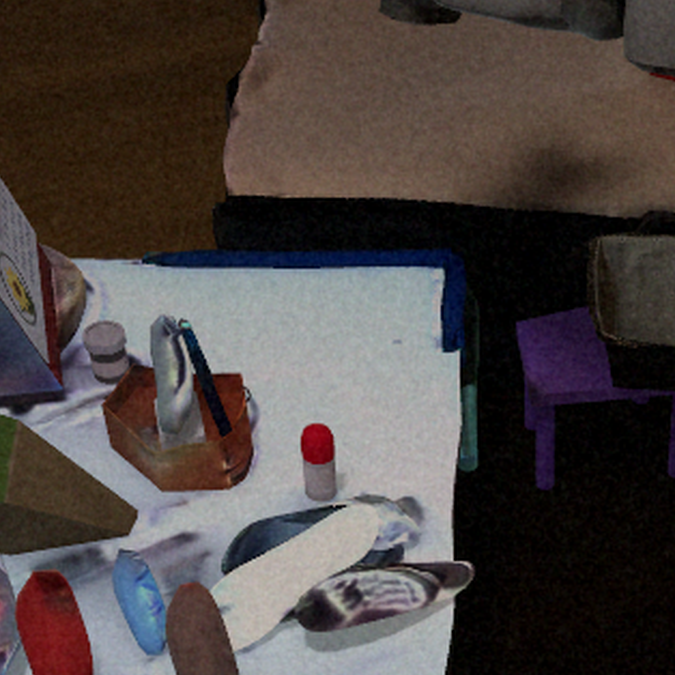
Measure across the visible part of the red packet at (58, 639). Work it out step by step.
Physical span: about 5.4 cm
Endpoints: (23, 651), (85, 630)
Span in pixels = sqrt((85 - 23)^2 + (651 - 630)^2) = 65 px
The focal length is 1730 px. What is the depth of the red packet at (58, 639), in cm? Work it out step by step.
Depth = focal length * physical span / span in pixels = 1730 * 5.4 / 65 = 143.7 cm
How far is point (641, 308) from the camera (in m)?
2.214
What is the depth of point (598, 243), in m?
2.167
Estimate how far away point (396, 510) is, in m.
1.783
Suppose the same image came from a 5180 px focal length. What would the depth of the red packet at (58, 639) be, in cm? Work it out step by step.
Depth = focal length * physical span / span in pixels = 5180 * 5.4 / 65 = 430.3 cm
